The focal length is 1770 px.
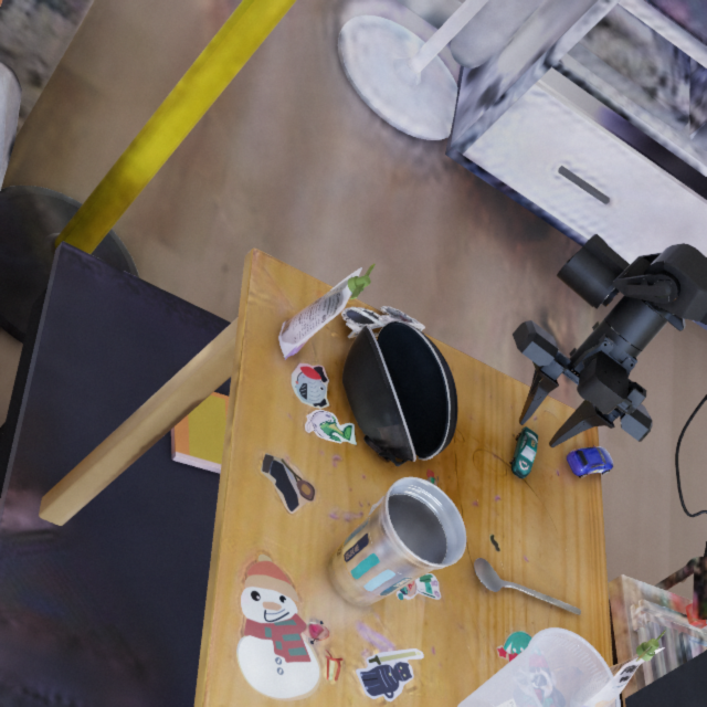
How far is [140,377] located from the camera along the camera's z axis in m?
2.524

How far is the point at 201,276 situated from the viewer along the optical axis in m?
3.328

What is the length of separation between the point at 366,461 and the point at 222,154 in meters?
1.763

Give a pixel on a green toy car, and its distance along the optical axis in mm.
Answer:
[519, 468], 2026 mm

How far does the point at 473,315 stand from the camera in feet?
12.351

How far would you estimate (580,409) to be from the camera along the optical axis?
206.9 centimetres

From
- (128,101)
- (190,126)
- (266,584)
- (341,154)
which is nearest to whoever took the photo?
(266,584)

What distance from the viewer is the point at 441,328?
3.674 m

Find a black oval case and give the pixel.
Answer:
(405, 405)

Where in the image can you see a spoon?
[485, 573]

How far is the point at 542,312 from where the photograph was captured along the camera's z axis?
392.3cm

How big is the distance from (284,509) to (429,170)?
225.6 centimetres

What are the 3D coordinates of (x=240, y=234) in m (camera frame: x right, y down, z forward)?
(-0.221, -0.232, 3.459)

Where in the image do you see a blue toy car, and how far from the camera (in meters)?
(578,460), 2.089 meters

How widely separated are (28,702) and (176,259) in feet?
4.352

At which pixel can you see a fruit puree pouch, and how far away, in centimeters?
(299, 333), 189.0 centimeters

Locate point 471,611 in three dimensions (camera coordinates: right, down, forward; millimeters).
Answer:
(124, 272, 1869)

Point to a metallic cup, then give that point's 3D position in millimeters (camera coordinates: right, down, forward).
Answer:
(390, 545), at (35, 183, 1694)

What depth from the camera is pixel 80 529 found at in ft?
7.593

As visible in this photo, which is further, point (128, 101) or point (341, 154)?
point (341, 154)

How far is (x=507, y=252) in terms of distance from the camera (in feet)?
13.016

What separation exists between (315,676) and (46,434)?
2.608 ft

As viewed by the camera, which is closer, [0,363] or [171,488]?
[171,488]
